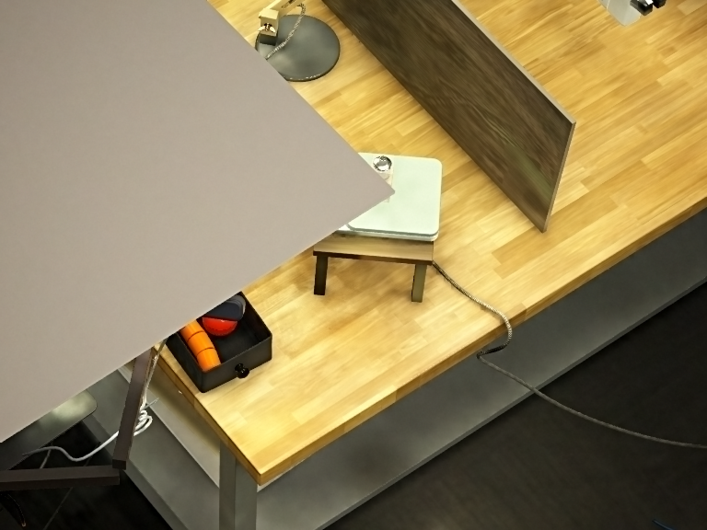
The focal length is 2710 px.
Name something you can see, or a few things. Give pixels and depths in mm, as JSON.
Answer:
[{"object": "dark wooden board", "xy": [525, 131], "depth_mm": 4490}, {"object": "orange carrot", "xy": [200, 341], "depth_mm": 4382}, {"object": "small brown stool", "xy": [390, 249], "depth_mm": 4381}]

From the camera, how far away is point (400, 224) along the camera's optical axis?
4.378 metres

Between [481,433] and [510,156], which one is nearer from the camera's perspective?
[510,156]

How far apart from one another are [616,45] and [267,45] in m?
0.624

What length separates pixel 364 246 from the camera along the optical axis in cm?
438.2

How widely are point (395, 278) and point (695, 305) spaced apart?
42.23 inches

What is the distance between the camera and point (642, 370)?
17.422 ft

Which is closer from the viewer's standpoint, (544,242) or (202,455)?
(544,242)

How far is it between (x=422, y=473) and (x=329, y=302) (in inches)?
29.82

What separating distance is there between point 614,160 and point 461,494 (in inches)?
31.20

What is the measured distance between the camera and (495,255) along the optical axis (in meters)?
4.564

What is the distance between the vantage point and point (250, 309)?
14.440ft

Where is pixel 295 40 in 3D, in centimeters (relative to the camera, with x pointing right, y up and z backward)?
(-10.3, 39.6, -478.9)

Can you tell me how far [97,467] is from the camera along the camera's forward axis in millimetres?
3899

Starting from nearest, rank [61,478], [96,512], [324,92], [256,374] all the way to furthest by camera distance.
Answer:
[61,478], [256,374], [324,92], [96,512]

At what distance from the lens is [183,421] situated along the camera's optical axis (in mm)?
4906

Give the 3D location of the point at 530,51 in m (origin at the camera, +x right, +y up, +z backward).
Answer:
(0.315, 0.381, -4.821)

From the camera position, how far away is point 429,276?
4532 mm
